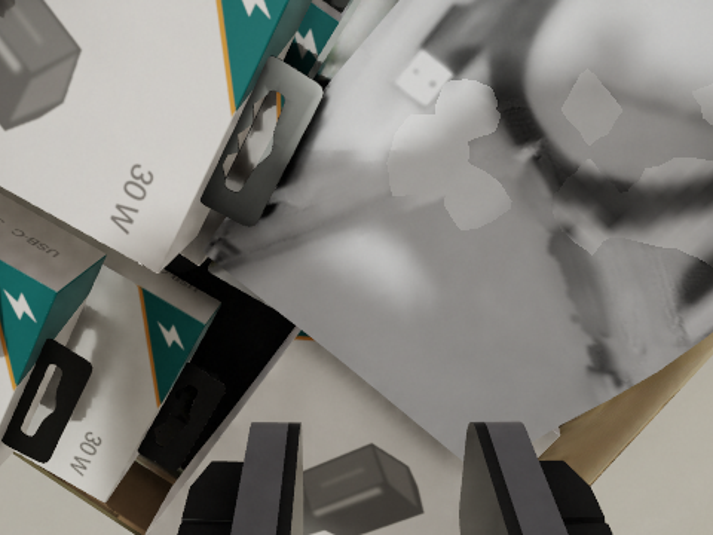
The charger box at (x=34, y=314) to the point at (x=278, y=483), how far? Use centimetres.
=> About 18.1cm
Determine the distance from the point at (x=455, y=284) to the point at (x=245, y=204). Use centimetres.
=> About 6.9cm
From the camera, how far is the charger box at (x=34, y=314)? Use centimetres.
=> About 24.6cm
The point at (x=278, y=483) is how far from the camera? Use centimetres.
=> About 9.2cm
Distance of the point at (x=437, y=226) relative to the point at (x=6, y=238)? Use centimetres.
=> About 14.1cm
How much distance separates the camera from the point at (x=6, y=238)? Use centimetres.
=> About 25.3cm
Estimate the distance that separates the point at (x=6, y=431) and the point at (x=707, y=141). Use centimetres.
=> About 24.7cm
The point at (x=437, y=226) — depth? Use centimetres.
=> About 23.8cm
